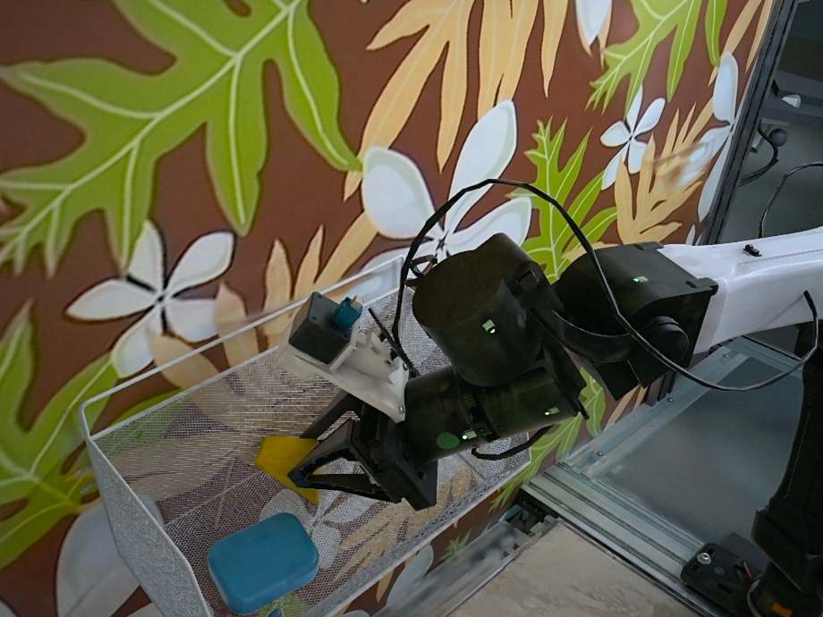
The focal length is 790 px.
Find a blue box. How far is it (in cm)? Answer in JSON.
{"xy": [237, 567], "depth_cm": 51.6}
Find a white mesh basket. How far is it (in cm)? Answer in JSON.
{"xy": [118, 499], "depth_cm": 47.7}
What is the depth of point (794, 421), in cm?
114.0
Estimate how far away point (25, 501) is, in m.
0.47
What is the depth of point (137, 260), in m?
0.45
